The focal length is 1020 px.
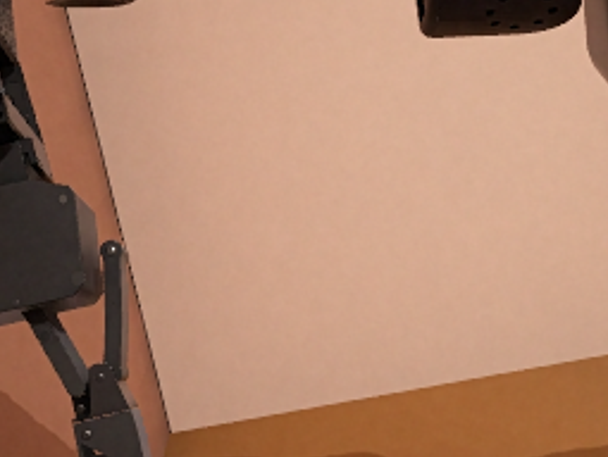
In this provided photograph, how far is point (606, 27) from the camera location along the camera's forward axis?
729mm

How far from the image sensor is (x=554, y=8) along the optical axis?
726mm

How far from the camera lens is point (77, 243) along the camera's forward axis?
389 mm

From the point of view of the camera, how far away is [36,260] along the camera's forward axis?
1.270 feet

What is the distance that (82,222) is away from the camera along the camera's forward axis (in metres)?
0.40

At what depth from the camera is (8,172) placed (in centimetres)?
39.6

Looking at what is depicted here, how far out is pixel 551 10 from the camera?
2.381 ft
